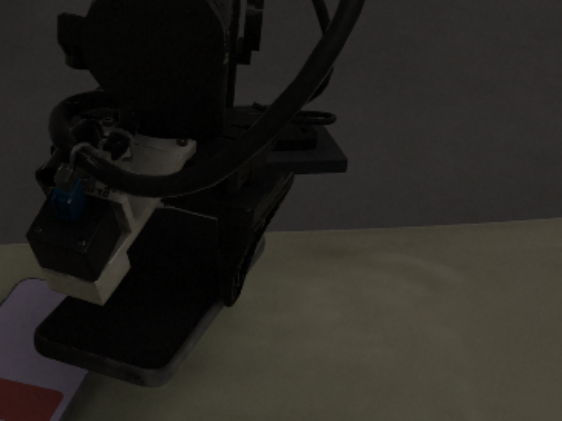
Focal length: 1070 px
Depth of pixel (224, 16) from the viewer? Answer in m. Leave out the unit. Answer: 0.427
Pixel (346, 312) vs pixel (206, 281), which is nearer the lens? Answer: pixel (206, 281)
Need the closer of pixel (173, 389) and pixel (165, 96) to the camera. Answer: pixel (165, 96)
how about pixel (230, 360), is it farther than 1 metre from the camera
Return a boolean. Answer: False
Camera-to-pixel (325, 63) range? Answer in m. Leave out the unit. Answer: 0.389
